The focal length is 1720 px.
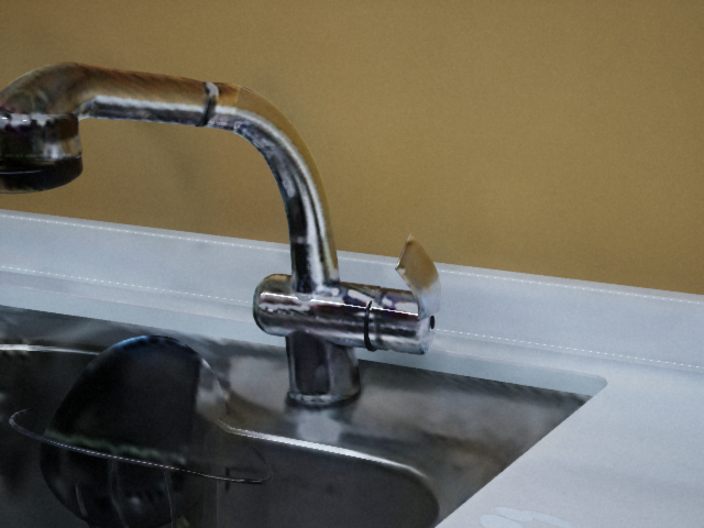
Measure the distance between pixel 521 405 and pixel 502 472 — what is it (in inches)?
6.03

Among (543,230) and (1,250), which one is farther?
(1,250)

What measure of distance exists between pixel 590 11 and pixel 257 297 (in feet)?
0.99

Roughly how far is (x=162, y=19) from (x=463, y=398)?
1.313ft

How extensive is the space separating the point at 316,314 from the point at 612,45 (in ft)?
0.89

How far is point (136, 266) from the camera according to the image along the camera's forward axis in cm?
142.1

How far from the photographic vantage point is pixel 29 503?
1394 millimetres

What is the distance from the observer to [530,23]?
1.20 metres

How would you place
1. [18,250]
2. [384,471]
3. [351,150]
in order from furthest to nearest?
[18,250]
[351,150]
[384,471]

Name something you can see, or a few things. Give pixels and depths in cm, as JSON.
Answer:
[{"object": "chrome faucet", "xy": [50, 125], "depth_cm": 96.8}]

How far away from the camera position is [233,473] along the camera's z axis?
3.846ft

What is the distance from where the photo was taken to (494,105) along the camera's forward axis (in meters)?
1.23

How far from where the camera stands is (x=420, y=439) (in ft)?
3.71

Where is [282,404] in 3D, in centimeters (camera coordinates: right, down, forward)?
(-4.9, 9.8, 120.1)

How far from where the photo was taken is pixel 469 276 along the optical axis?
4.136 feet

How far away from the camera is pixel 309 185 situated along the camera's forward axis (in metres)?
1.16

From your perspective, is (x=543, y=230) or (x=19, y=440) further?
(x=19, y=440)

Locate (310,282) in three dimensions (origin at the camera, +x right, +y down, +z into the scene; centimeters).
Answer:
(-2.8, 1.2, 117.9)
